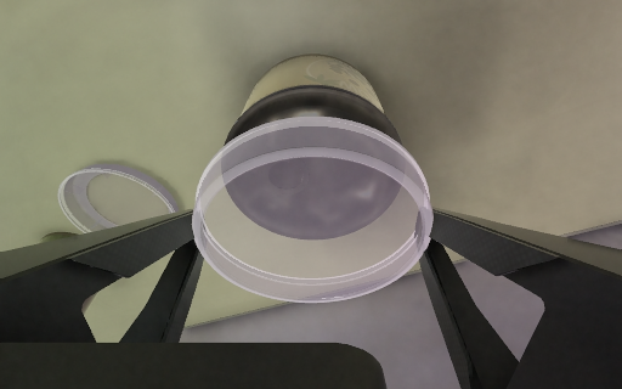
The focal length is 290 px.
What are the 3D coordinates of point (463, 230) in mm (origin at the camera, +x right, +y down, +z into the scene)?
(40, 9, 75)

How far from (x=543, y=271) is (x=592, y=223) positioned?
227mm

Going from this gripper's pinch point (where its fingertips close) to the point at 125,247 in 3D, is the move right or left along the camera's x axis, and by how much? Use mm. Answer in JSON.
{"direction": "left", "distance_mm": 40}

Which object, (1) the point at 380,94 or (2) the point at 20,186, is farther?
(2) the point at 20,186

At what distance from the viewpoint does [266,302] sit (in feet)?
0.927

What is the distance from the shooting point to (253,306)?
0.288 meters

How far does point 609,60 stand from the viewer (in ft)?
0.466

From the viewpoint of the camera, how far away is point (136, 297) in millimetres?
278

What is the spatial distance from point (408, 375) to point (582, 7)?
0.227m

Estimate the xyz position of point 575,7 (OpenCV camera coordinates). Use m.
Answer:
(0.117, -0.083, 0.129)

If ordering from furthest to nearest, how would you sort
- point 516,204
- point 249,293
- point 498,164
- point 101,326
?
point 101,326 → point 249,293 → point 516,204 → point 498,164

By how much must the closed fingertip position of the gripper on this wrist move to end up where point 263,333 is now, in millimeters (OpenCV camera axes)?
(-46, 119, 164)

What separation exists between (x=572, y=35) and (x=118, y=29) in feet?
0.696

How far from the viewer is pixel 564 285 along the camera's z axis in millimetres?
50

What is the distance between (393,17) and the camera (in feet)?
0.431

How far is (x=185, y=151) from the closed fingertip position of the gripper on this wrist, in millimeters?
108

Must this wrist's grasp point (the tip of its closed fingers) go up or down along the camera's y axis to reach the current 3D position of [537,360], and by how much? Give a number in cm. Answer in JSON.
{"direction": "down", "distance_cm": 2.0}

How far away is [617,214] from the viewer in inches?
8.15

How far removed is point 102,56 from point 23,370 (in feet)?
0.532

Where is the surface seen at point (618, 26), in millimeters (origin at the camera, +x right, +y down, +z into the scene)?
(141, -77, 133)

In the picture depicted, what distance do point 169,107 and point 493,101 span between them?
17.6 cm

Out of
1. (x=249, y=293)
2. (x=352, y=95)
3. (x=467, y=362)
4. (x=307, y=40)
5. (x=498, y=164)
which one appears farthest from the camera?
(x=249, y=293)

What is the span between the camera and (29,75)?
14.8 cm

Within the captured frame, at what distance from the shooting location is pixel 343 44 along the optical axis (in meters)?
0.138

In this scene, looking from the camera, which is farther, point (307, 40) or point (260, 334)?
point (260, 334)

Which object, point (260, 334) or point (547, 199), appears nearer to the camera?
point (547, 199)

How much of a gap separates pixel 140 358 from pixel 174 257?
77 mm
